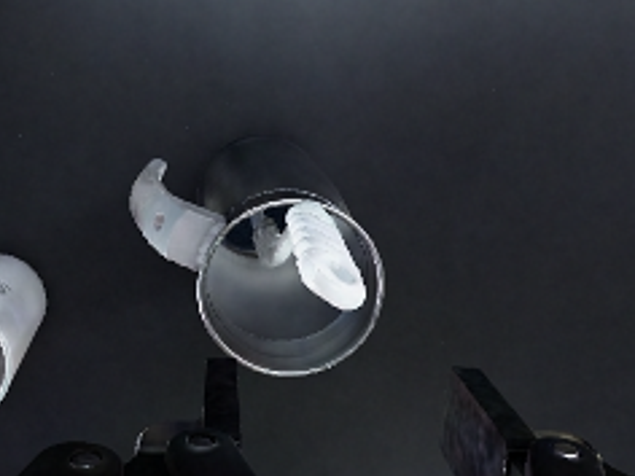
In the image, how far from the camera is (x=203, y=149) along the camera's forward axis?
1.761ft

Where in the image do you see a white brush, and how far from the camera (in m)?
(321,238), 0.248 m

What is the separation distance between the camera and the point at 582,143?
22.61 inches

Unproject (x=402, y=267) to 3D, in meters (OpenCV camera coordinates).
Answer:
(0.064, 0.024, 0.578)

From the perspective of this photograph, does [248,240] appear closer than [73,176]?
Yes

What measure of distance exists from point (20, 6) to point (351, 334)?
1.102 feet

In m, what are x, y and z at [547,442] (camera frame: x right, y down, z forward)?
(0.040, 0.036, 0.132)

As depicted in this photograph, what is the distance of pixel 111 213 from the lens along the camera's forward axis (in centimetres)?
53.8

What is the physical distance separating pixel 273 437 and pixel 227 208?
0.978 feet

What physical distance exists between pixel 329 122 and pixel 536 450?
43.4 cm

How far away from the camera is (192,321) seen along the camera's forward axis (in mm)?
566

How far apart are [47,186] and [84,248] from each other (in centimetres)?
5.3

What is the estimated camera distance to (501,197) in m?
0.576

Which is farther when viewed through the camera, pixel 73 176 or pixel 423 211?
pixel 423 211

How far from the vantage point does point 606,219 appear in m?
0.591

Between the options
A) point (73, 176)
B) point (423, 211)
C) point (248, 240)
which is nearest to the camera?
point (248, 240)

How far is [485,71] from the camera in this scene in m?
0.552

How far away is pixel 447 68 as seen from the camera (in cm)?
54.7
